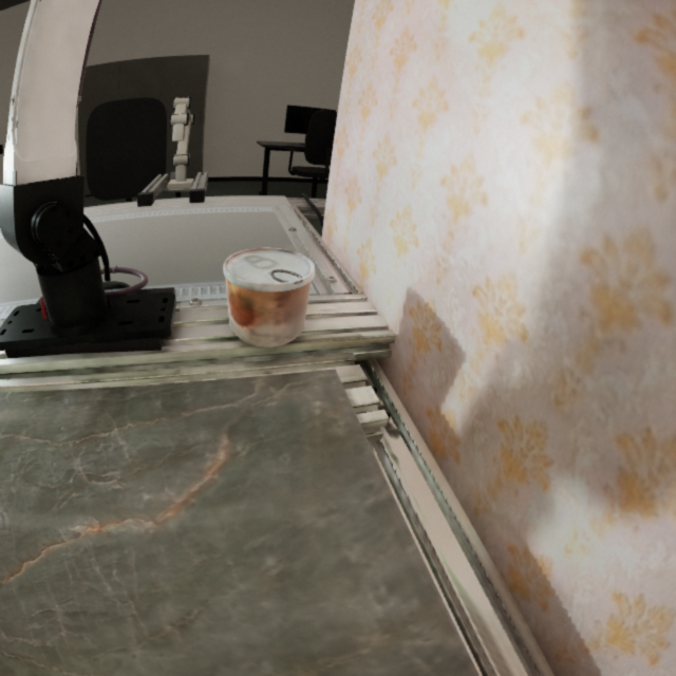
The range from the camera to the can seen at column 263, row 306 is 27cm.
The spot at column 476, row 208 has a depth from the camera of 22cm.
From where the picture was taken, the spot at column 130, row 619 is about 11cm away.
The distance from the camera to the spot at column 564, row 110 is 13cm.
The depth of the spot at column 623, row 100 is 10cm.
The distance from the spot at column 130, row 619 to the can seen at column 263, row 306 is 24cm.
